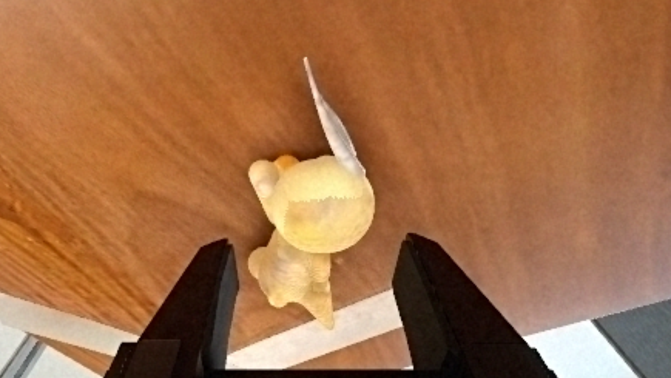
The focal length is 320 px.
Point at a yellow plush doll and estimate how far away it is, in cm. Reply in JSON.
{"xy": [338, 195], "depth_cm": 8.9}
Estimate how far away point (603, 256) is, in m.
0.140
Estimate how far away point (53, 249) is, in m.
0.135
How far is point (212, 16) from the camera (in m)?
0.088
